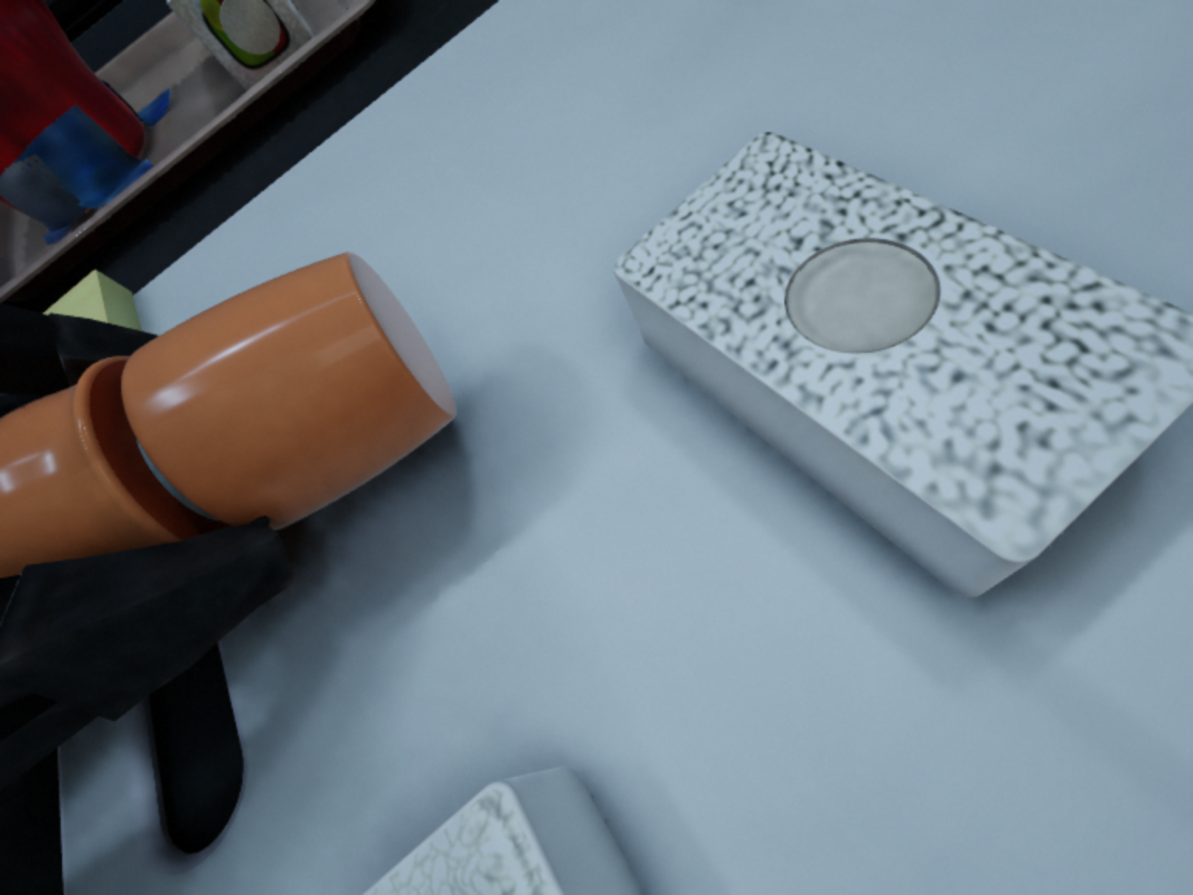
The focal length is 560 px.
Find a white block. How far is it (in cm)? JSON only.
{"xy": [861, 348], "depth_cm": 7.4}
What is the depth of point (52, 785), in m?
0.124
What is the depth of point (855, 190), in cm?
8.5
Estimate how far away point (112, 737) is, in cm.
11.6
